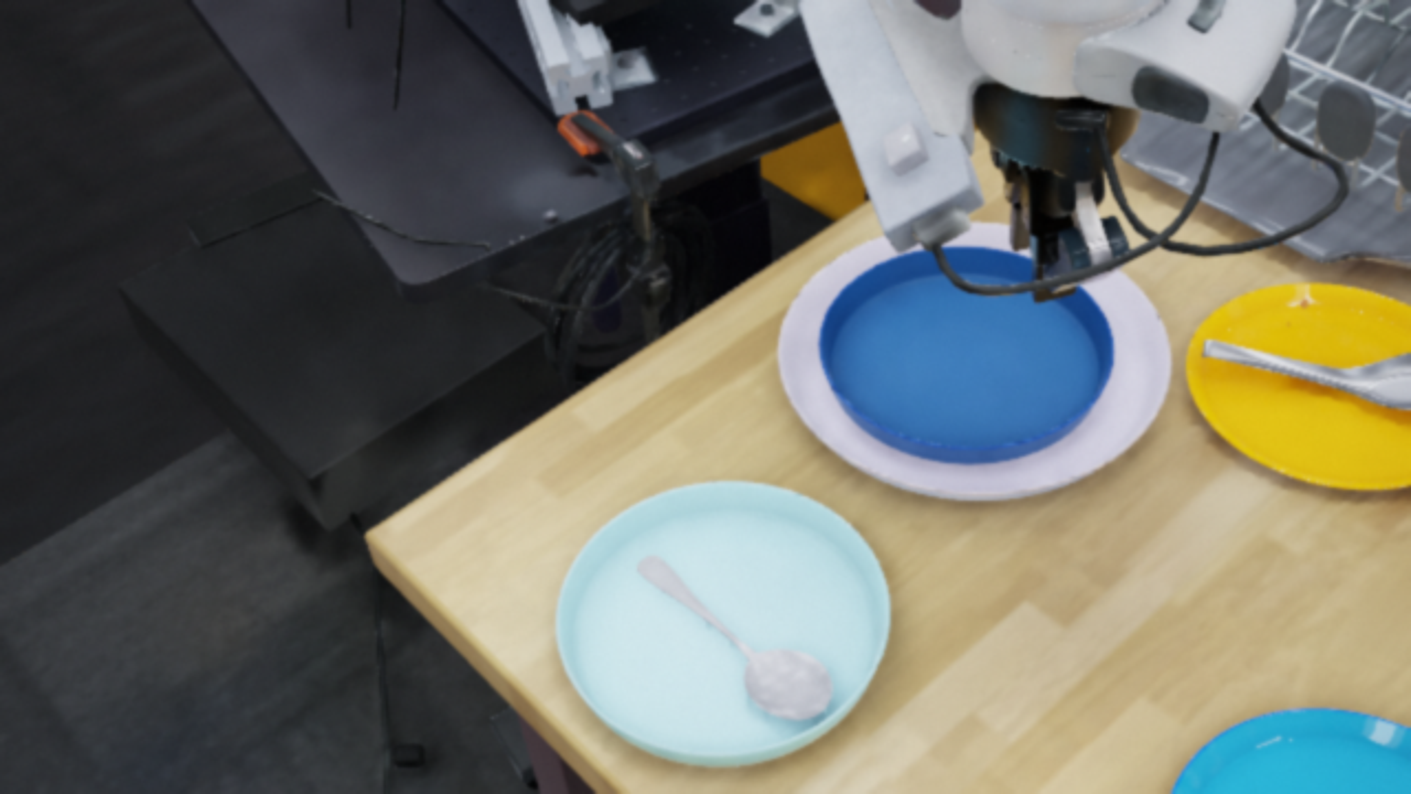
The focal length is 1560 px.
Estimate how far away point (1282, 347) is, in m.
0.990
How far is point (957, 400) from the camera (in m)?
0.976
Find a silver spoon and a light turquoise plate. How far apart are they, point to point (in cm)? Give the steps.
Silver spoon: pixel (799, 693), depth ≈ 83.6 cm
Light turquoise plate: pixel (821, 572), depth ≈ 89.5 cm
Offset in the image plane ≈ 6.1 cm
Depth offset = 89.5 - 83.6 = 5.9 cm
Straight-line distance = √(offset in the image plane² + depth offset²) = √(6.1² + 5.9²) = 8.5 cm
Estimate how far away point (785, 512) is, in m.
0.920
